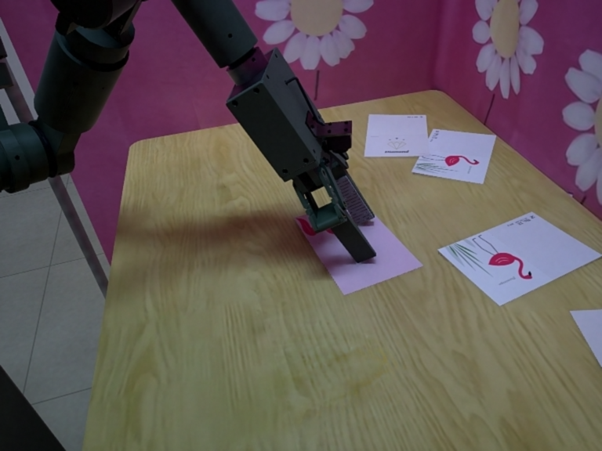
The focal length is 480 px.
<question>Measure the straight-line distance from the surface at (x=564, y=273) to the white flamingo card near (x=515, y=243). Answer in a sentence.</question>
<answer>It's about 6.0 cm.</answer>
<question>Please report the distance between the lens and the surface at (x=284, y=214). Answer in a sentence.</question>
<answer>Its depth is about 61.8 cm.</answer>
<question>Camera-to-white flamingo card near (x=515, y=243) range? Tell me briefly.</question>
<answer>Looks like 53.4 cm.</answer>
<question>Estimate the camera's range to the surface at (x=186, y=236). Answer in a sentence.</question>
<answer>The camera is 59.9 cm from the surface at (x=186, y=236).</answer>
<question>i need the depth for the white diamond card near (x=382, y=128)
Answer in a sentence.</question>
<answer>The white diamond card near (x=382, y=128) sits about 77.8 cm away.</answer>
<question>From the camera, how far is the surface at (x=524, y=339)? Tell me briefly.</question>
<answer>Approximately 43.4 cm.</answer>
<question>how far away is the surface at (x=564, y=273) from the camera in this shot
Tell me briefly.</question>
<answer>Close to 49.1 cm.</answer>
